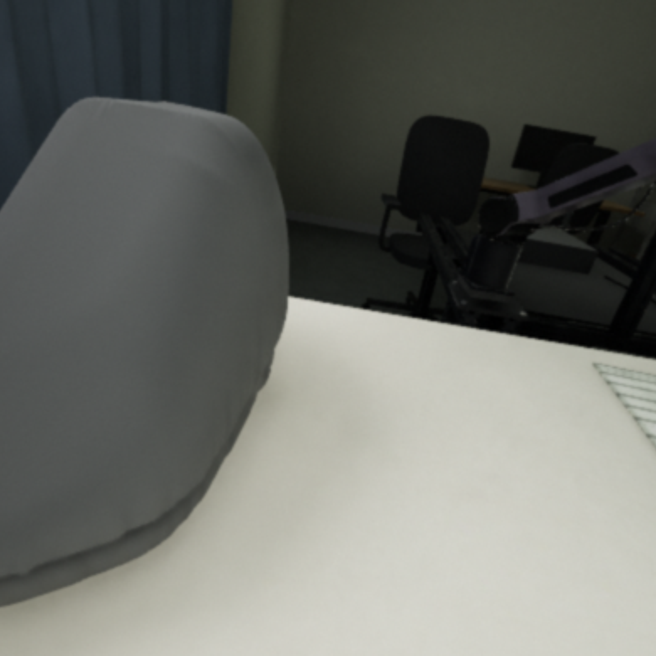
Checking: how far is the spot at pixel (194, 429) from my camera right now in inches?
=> Roughly 10.3 inches.
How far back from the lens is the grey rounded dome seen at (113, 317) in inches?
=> Roughly 9.6 inches.
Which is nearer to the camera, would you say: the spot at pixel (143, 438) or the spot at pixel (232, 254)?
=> The spot at pixel (143, 438).
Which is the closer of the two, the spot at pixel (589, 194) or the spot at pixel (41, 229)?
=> The spot at pixel (41, 229).
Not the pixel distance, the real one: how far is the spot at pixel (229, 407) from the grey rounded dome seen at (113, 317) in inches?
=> Roughly 3.9 inches.
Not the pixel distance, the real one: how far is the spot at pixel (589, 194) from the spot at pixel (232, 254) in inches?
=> Roughly 20.0 inches.
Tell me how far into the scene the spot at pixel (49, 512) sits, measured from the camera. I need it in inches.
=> Roughly 8.9 inches.
